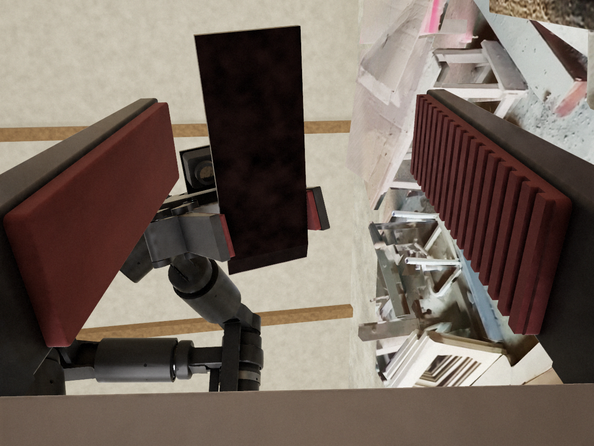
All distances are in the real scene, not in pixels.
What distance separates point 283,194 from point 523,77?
5.953 ft

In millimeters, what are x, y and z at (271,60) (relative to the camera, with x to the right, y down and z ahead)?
(-11, -70, 196)

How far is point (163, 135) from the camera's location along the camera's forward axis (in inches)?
4.45

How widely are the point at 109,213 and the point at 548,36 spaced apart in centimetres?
190.9

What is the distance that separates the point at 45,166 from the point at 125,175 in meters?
0.018

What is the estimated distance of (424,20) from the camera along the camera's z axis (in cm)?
152.7

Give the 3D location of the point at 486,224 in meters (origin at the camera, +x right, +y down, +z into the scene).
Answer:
(0.032, 0.000, 0.076)

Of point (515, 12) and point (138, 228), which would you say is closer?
point (138, 228)

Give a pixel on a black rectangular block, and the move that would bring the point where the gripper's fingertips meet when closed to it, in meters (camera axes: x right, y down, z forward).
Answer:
[236,92], offset (-0.025, -0.032, 0.071)

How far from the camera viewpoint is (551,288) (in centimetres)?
6.1

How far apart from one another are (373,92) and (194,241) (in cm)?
168.1

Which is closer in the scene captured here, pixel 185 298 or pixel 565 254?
pixel 565 254

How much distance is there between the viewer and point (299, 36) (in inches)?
7.66

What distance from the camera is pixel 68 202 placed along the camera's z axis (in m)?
0.067

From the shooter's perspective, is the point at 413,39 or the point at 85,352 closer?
the point at 85,352

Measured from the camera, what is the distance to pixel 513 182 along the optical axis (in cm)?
6.5

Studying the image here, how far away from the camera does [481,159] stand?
0.249 feet

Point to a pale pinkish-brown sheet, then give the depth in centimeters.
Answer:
(389, 109), 197.5 centimeters

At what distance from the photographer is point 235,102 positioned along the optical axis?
19.9cm
